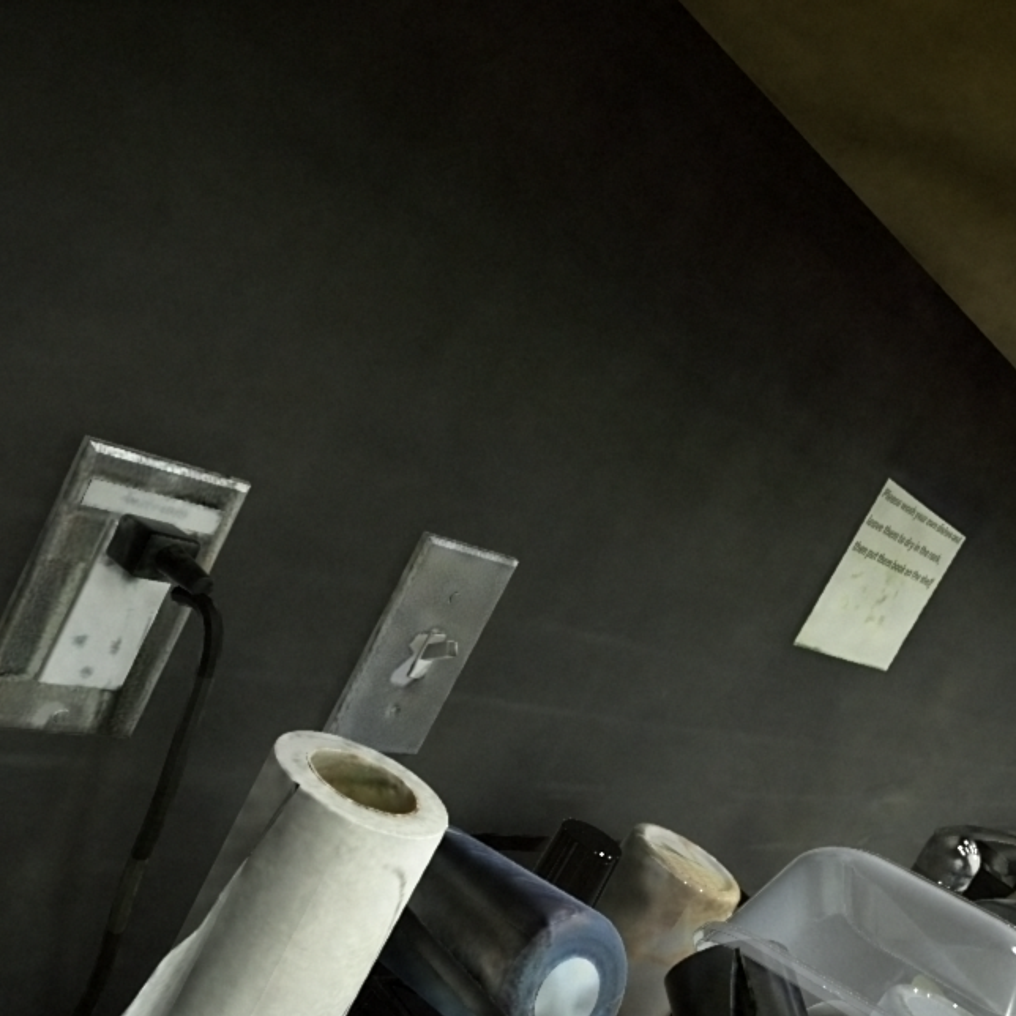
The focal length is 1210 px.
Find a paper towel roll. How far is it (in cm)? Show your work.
Position in the image: (265, 931)
Opposite edges: (205, 881), (365, 978)
Apparent span = √((365 - 205)² + (978 - 881)²) = 187 px
Real span ≈ 6.4 cm
Distance from the camera = focal length × real span / apparent span = 1210 × 6.4 / 187 = 41.4 cm
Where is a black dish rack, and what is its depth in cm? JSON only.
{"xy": [458, 974], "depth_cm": 49.8}
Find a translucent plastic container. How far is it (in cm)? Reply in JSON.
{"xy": [909, 971], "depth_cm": 54.5}
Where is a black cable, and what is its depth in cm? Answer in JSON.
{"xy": [150, 827], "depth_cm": 41.6}
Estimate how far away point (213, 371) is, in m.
0.42
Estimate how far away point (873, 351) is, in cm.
72.0
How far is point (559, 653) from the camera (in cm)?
64.9
